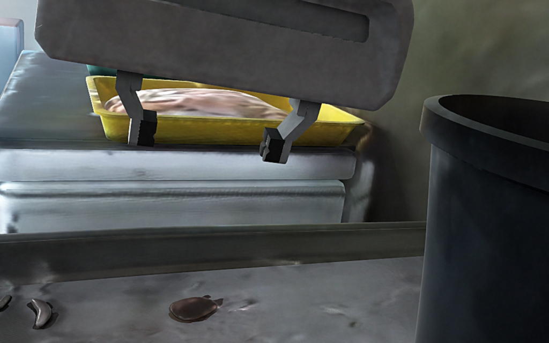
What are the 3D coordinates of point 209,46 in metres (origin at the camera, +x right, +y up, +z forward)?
(-0.034, 0.066, 0.286)

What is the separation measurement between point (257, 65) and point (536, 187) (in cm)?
15.3

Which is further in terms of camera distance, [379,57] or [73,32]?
[379,57]

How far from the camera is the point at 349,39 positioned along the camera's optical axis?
0.304 meters

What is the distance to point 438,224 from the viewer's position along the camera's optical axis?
0.340 meters

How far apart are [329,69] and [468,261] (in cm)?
13.5

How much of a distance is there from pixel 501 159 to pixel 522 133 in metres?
0.223

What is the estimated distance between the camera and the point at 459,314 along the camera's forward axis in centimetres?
32.3

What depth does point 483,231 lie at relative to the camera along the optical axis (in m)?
0.294

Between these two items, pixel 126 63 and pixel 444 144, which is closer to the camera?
pixel 126 63

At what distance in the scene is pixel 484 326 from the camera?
1.000 ft

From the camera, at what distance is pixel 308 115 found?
0.326 metres

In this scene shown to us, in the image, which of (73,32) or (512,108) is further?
(512,108)

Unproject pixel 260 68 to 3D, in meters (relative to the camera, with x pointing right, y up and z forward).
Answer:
(-0.008, 0.056, 0.298)

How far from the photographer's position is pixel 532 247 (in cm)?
27.0

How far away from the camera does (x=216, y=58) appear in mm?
290

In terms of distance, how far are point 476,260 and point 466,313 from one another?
0.036 metres
